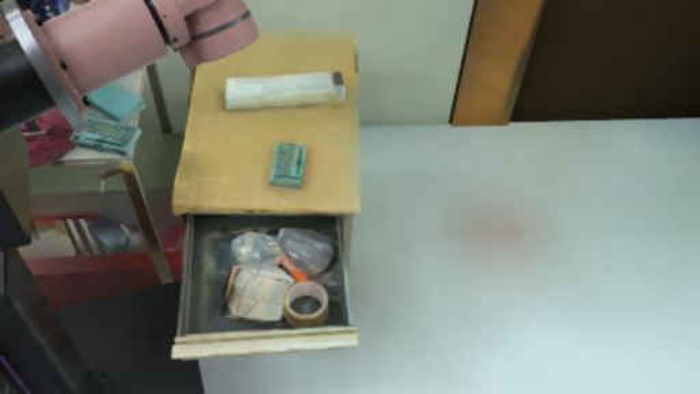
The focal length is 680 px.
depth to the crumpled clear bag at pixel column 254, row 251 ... 4.9ft
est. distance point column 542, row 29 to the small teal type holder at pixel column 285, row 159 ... 3.7ft
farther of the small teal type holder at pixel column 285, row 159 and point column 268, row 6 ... point column 268, row 6
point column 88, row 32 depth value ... 2.5ft
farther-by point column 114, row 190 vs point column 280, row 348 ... 1.4ft
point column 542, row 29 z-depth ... 7.3ft
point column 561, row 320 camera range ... 6.6ft
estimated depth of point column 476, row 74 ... 7.6ft
